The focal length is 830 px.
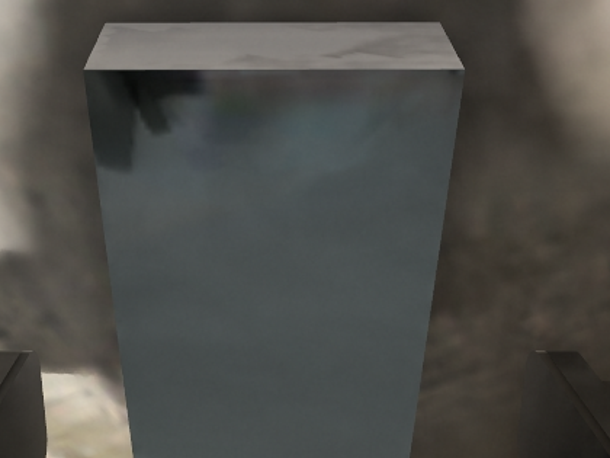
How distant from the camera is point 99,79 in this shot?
4.29 inches

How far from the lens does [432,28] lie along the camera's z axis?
4.90 inches

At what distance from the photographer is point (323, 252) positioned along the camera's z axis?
0.126 metres

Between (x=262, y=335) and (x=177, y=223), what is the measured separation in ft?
0.082

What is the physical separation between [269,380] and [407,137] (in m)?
0.049

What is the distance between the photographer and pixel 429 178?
12.0 centimetres

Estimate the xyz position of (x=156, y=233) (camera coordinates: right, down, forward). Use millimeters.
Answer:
(-22, 1, 123)

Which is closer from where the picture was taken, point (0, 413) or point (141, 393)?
point (0, 413)

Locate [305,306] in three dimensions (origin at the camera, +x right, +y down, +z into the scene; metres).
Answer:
(0.000, 0.012, 0.131)

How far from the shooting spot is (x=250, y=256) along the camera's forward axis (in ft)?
0.412

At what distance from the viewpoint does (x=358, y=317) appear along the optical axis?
133 mm

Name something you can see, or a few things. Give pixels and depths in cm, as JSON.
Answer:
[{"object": "blue-grey block", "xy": [292, 131], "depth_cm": 11.5}]

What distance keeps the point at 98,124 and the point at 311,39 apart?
0.033m

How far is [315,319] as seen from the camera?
13.3 cm

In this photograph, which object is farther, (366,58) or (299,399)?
(299,399)

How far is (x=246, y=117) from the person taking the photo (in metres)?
0.113

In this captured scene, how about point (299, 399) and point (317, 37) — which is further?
point (299, 399)

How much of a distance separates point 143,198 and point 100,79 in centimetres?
1.9
